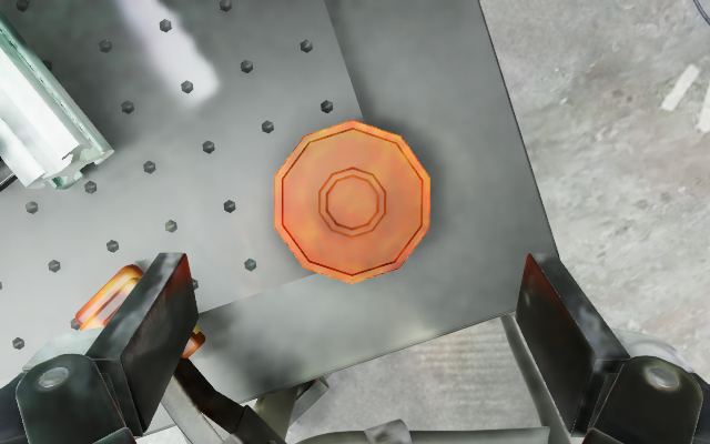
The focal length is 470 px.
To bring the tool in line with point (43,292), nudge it left.
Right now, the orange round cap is 50 mm from the gripper tips.
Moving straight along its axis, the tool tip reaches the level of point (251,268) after 49 mm.
